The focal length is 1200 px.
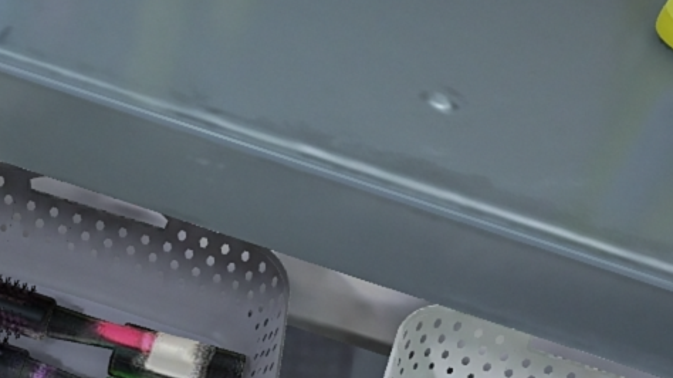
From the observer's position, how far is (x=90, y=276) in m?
0.76

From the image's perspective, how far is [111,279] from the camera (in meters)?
0.76

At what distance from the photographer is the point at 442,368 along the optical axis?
0.76 m

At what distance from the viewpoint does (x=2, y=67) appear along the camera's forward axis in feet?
0.92

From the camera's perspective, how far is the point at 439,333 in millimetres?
747

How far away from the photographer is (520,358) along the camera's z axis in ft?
2.48

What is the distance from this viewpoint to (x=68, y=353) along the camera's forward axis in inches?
28.52

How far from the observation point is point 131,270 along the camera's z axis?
0.76 m

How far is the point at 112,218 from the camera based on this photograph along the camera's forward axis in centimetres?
74.4
